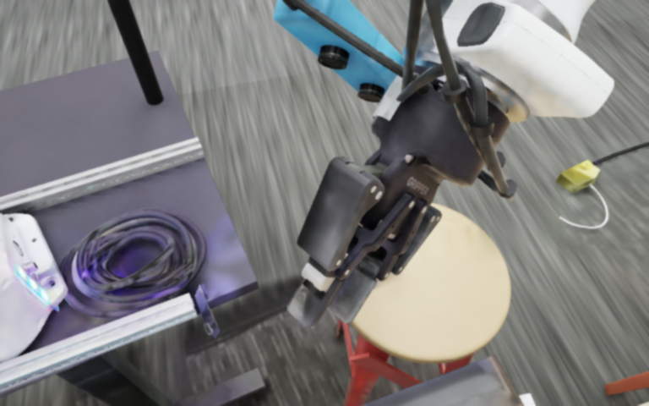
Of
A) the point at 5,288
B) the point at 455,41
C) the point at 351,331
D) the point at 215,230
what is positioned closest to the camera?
the point at 455,41

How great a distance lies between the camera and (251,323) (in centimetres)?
152.6

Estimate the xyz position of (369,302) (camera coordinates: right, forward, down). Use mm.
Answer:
(84, 839, 184)

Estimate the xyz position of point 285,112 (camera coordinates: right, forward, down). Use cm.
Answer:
(-18.4, 211.9, -42.1)

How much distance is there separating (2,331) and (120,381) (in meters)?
0.473

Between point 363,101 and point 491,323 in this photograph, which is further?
point 363,101

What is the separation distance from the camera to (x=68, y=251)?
62.5cm

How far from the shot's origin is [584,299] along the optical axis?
5.172 ft

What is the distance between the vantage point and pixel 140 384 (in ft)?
3.383

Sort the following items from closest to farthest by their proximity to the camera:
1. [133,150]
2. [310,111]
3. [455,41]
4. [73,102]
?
[455,41], [133,150], [73,102], [310,111]

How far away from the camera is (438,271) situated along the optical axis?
0.877 meters

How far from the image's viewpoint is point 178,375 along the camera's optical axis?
4.687 ft

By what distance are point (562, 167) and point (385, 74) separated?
1883mm

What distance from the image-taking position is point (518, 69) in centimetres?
20.7

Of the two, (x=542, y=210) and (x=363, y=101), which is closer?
(x=542, y=210)

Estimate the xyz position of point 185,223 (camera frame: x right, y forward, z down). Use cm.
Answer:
(-20.2, 66.0, 3.0)

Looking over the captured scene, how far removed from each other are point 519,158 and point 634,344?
2.703 feet

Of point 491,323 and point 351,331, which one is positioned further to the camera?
point 351,331

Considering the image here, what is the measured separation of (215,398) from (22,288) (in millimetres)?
916

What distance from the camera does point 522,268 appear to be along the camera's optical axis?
1645mm

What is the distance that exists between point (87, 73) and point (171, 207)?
0.376 metres

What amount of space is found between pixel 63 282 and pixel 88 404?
3.307 feet

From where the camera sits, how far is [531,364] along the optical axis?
56.92 inches
